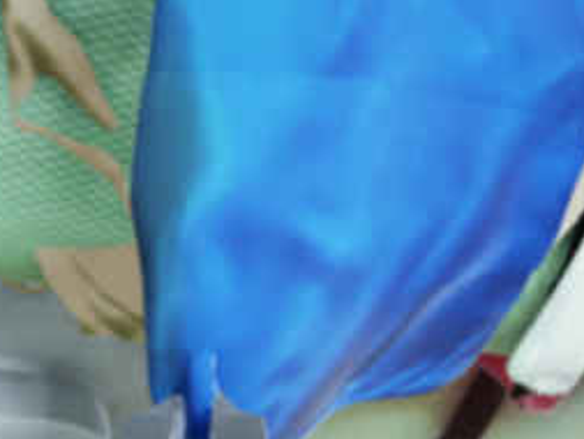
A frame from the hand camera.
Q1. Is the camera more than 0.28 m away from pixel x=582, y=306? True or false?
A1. true

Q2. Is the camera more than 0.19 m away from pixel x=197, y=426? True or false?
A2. false

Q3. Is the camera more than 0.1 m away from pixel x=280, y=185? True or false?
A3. true

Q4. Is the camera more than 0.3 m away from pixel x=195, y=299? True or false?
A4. false

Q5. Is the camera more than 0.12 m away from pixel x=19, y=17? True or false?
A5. true

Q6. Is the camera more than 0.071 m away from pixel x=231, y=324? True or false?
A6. true

